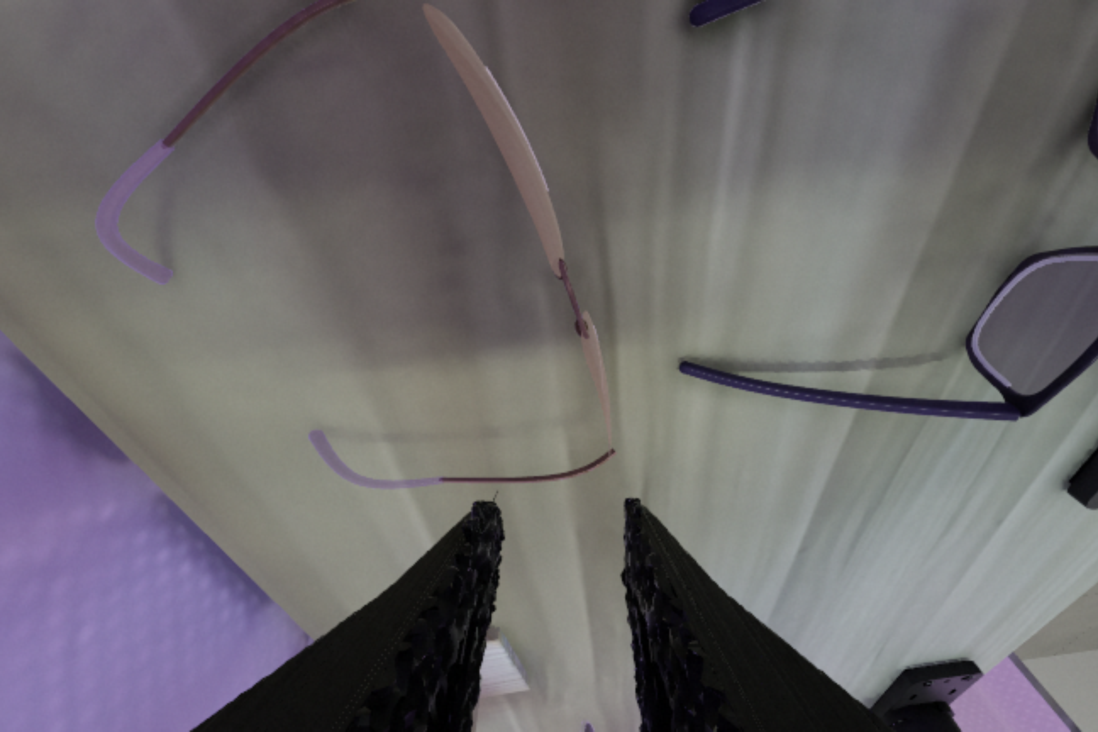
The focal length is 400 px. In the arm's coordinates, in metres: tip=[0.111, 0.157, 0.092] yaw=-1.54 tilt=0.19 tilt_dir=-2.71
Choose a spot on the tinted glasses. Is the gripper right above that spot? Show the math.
Tinted glasses: pixel (524, 156)
Spot straight below the gripper: (552, 350)
Gap right in the image ≈ -0.007 m
Gap up in the image ≈ 0.070 m
Image right, in the arm's axes = (cos(yaw), sin(yaw)) = (cos(-1.54), sin(-1.54)) = (0.031, -1.000)
Image up, in the arm's axes = (-sin(yaw), cos(yaw)) = (1.000, 0.031)
Move = gap right × image right + gap up × image up = -0.007 × (0.031, -1.000) + 0.070 × (1.000, 0.031) = (0.070, 0.009) m
New position = tip + move = (0.111, 0.157) + (0.070, 0.009) = (0.181, 0.166) m
Length of the move = √(0.070² + 0.009²) = 0.071 m
Lined up (within 0.02 m)? 0.071 ≥ 0.02, so no
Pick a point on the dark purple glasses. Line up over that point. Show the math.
Dark purple glasses: pixel (1042, 339)
Spot straight below the gripper: (552, 350)
Gap right in the image ≈ 0.176 m
Gap up in the image ≈ 0.014 m
Image right, in the arm's axes = (cos(yaw), sin(yaw)) = (cos(-1.54), sin(-1.54)) = (0.031, -1.000)
Image up, in the arm's axes = (-sin(yaw), cos(yaw)) = (1.000, 0.031)
Move = gap right × image right + gap up × image up = 0.176 × (0.031, -1.000) + 0.014 × (1.000, 0.031) = (0.019, -0.176) m
New position = tip + move = (0.111, 0.157) + (0.019, -0.176) = (0.130, -0.019) m
Length of the move = √(0.019² + (-0.176)²) = 0.177 m
Already lined up (within 0.02 m)? 0.177 ≥ 0.02, so no
